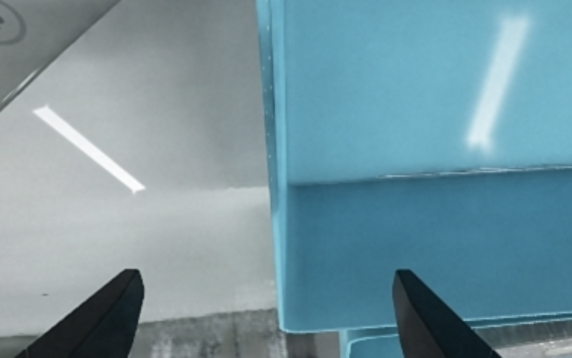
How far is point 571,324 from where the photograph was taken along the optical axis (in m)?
0.329

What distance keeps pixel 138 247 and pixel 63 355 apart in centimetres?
28.8

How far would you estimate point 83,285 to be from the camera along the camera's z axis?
44.0cm

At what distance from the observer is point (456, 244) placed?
11.21 inches

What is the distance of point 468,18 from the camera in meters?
0.199

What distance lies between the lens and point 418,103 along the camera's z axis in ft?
0.801

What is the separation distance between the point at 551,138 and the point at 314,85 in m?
0.157

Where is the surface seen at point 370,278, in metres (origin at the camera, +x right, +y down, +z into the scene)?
(0.050, 0.057, 0.275)

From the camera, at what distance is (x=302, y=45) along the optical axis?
20.6 cm

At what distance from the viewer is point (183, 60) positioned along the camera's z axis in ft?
0.697

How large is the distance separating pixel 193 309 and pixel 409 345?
0.433 m

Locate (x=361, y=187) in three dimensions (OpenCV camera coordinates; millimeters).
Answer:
(49, 5, 302)

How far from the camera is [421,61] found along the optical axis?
219 mm

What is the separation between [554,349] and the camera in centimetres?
35.5

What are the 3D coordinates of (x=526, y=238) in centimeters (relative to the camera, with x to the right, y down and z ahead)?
(14.7, 3.6, 28.6)

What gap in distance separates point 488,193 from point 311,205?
0.114m

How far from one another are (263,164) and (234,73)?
7.9 centimetres
